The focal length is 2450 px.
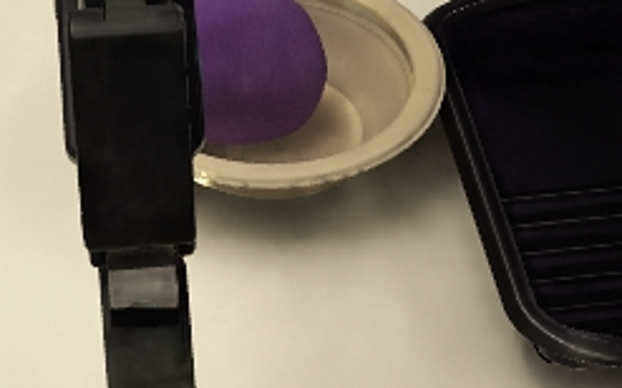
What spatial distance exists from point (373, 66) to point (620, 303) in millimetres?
175

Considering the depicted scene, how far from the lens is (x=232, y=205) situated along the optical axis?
3.550ft

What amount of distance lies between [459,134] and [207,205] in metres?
0.115

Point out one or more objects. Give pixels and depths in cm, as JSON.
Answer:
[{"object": "black tray", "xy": [605, 175], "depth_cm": 110.0}]

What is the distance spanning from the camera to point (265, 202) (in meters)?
1.084

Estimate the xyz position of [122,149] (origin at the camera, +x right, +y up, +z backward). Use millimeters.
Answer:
(-44, 10, -573)

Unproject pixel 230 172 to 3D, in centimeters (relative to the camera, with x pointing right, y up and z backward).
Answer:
(-3.4, 0.9, -104.0)

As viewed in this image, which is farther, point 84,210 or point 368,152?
point 368,152

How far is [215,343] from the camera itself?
1.017 meters

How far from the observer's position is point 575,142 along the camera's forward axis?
111.7cm

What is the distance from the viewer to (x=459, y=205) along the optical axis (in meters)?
1.086

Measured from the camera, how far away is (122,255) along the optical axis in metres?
0.596

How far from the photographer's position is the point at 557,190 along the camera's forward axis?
109.1 cm

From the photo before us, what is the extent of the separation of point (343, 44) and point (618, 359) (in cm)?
24.0

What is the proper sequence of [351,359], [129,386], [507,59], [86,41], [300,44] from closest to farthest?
[86,41] → [129,386] → [351,359] → [300,44] → [507,59]

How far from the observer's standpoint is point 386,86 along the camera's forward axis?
1124 mm

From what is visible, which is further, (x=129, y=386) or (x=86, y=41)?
(x=129, y=386)

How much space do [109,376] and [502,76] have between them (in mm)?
566
